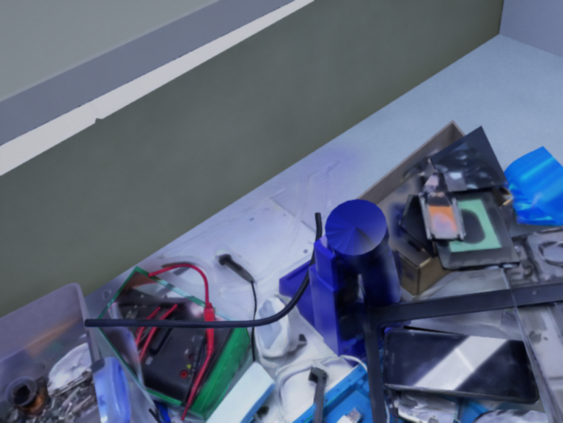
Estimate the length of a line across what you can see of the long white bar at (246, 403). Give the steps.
Actual size ≈ 3.2 cm
Opposite edges: (230, 390), (255, 411)
Apparent size = √((255 - 230)² + (411 - 390)²) = 33 px
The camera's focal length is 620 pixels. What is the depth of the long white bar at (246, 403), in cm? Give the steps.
Depth = focal length × actual size / apparent size = 620 × 3.2 / 33 = 60.1 cm
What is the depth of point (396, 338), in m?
0.619
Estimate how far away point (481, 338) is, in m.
0.611
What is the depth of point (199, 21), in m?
0.270
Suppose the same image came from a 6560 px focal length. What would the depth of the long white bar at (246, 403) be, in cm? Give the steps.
Depth = focal length × actual size / apparent size = 6560 × 3.2 / 33 = 636.1 cm
